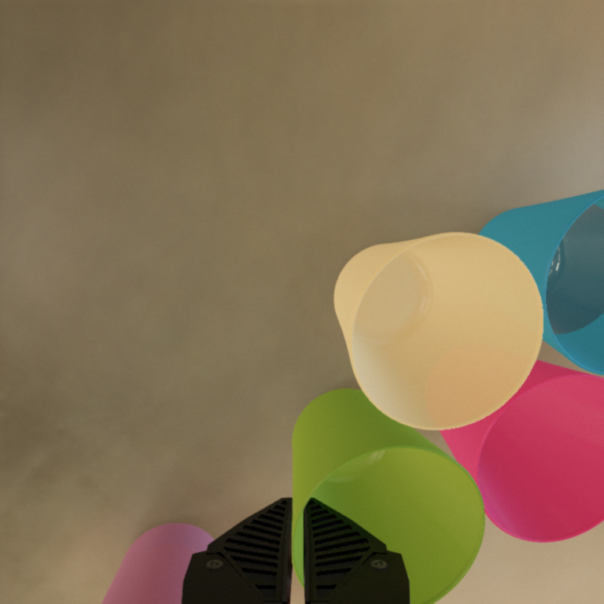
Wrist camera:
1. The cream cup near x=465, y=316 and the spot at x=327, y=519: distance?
roughly 0.12 meters
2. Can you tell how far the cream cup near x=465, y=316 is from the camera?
roughly 0.23 meters
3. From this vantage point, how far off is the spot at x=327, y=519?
roughly 0.17 meters
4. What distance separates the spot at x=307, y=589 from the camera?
roughly 0.12 meters
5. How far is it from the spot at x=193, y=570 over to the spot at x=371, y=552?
roughly 0.05 meters
